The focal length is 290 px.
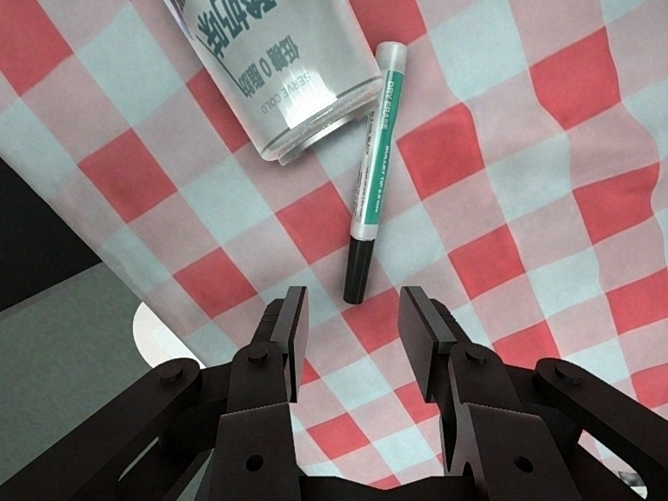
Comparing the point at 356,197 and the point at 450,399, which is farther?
the point at 356,197

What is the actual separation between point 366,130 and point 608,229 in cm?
16.5

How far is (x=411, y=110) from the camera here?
0.154 metres

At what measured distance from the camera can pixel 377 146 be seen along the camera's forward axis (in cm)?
15.4

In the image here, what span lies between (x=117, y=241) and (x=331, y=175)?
0.140 m

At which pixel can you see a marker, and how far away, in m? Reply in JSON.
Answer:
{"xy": [369, 181], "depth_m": 0.161}

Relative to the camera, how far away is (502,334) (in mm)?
211

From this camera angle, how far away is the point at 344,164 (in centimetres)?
16.4

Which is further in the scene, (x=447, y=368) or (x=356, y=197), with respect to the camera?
(x=356, y=197)

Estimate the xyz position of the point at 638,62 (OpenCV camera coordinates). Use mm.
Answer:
(163, -101, 155)

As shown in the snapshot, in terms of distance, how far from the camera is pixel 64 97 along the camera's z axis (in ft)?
0.509

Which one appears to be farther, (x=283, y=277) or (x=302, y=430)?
(x=302, y=430)

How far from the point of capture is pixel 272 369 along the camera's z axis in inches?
2.67

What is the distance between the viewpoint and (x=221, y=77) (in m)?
0.113

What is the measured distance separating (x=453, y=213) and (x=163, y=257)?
185 mm

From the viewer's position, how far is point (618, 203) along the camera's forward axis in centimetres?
17.6

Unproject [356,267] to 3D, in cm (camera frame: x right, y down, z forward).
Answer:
(1.4, 1.0, 17.8)

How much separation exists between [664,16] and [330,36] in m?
0.181
